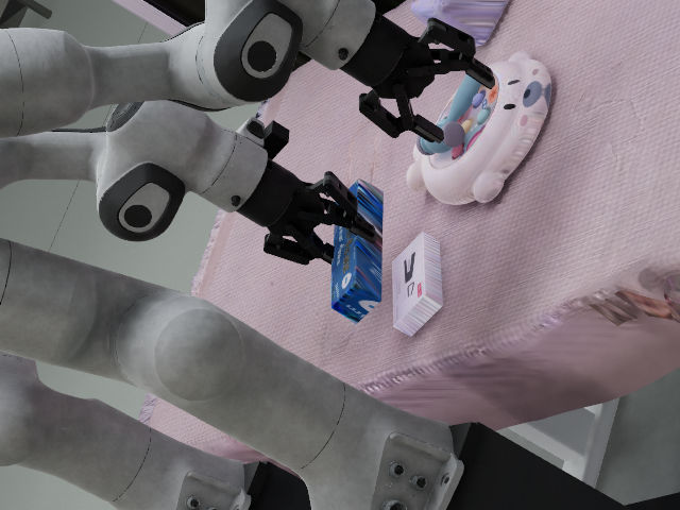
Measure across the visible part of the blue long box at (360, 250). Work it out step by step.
Actual size ≈ 6.1 cm
Opposite edges: (334, 250), (382, 251)
Size in the image = √((382 - 334)² + (251 - 250)²) = 48 px
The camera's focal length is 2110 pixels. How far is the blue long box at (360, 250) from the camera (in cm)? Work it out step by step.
Distance from the camera = focal length · actual size / size in the image = 2110 · 6.1 / 48 = 268.1 cm
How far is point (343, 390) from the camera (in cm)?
226.5
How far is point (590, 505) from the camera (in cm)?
237.5
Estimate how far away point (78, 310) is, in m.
2.12
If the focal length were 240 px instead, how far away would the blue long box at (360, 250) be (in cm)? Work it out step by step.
Distance from the camera = focal length · actual size / size in the image = 240 · 6.1 / 48 = 30.5 cm
